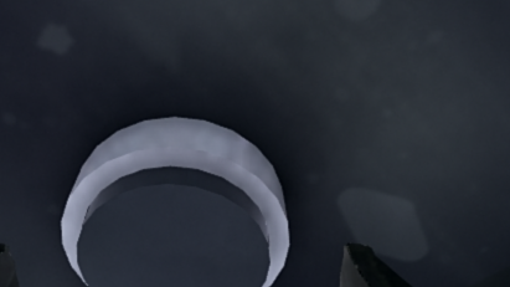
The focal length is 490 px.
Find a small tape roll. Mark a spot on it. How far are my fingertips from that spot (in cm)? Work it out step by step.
Where the fingertips would meet: at (178, 266), depth ~ 10.6 cm
Small tape roll: at (148, 247), depth ~ 10.5 cm
Forward = object depth - fingertip depth = 10.5 - 10.6 = -0.1 cm
Right of the fingertips ~ -0.6 cm
Down from the fingertips ~ -0.4 cm
Distance = sqrt(forward**2 + right**2 + down**2) = sqrt((-0.1)**2 + (-0.6)**2 + (-0.4)**2) = 0.7 cm
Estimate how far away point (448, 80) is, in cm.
10.6
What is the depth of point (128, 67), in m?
0.104
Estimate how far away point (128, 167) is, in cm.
10.2
